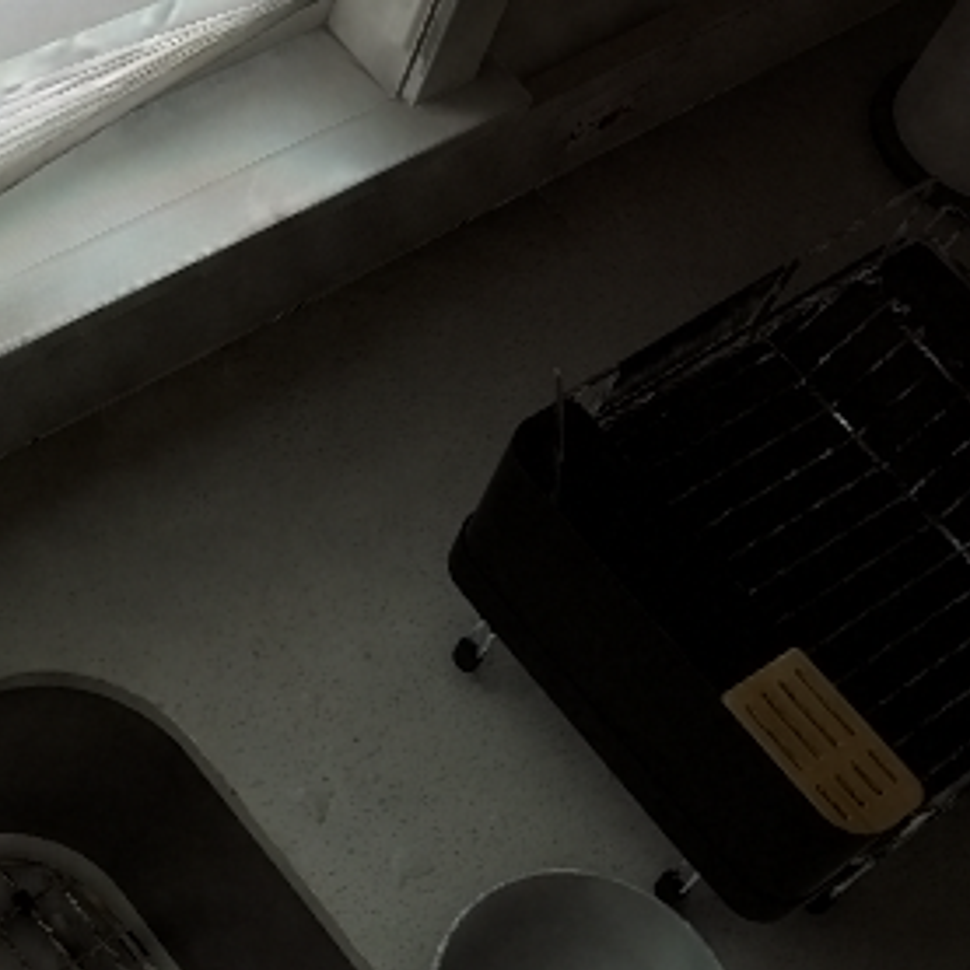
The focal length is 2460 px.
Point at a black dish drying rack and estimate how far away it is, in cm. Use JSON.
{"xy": [929, 516], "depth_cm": 156.0}
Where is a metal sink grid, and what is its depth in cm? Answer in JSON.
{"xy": [138, 950], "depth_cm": 164.9}
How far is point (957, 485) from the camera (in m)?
1.627
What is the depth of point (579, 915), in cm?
144.8
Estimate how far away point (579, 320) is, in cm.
169.3
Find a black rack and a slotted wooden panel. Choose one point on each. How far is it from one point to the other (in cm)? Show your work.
Black rack: pixel (590, 569), depth ~ 137.8 cm
Slotted wooden panel: pixel (838, 744), depth ~ 134.1 cm
Offset across the image ~ 16.2 cm
Depth offset = 137.8 - 134.1 = 3.7 cm
Straight-line distance = sqrt(offset across the image**2 + depth offset**2) = sqrt(16.2**2 + 3.7**2) = 16.6 cm
